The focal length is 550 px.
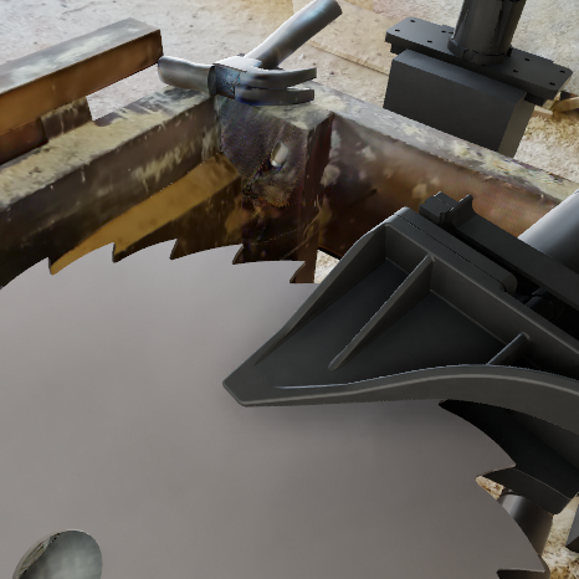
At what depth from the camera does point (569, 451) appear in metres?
0.181

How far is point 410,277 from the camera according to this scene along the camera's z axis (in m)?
0.176

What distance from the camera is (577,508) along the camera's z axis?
3.065 feet

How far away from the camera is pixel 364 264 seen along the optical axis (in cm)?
19.3

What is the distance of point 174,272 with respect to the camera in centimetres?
25.5

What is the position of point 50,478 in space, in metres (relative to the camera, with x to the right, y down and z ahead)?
(-0.086, 0.070, 0.195)

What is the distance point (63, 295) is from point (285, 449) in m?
0.132

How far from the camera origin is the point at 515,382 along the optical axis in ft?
0.486

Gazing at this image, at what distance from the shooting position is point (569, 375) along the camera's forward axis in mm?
152

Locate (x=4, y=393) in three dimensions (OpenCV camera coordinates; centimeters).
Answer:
(-11.5, 4.4, 22.4)

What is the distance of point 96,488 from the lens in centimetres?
19.0

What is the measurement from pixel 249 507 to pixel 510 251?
12.1 centimetres

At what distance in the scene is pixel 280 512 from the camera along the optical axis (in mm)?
173

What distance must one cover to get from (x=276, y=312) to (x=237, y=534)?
92 mm

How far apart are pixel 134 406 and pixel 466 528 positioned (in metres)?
0.129

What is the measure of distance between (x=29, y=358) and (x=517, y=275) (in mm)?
197

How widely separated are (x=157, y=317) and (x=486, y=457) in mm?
145

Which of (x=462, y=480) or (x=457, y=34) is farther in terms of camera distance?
(x=457, y=34)

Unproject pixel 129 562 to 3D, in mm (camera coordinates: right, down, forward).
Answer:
(-52, 90, 171)
